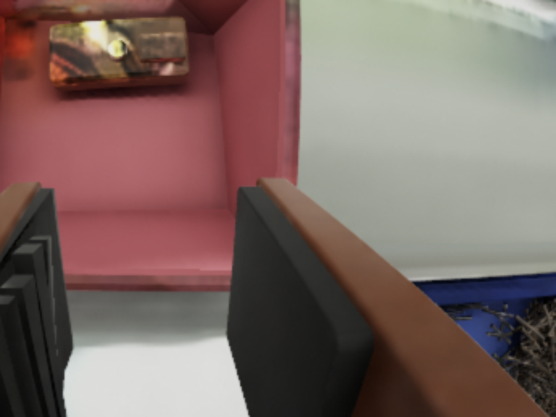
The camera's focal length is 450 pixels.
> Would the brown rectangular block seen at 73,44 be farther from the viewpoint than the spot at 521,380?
no
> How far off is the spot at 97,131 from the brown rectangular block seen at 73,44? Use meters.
Around 0.041 meters, point to point.
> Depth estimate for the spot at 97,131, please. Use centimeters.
About 18.8 centimeters.
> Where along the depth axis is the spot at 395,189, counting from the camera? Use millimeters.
About 354 millimeters.
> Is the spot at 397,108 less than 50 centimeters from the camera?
yes
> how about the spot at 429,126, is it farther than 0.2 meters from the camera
yes
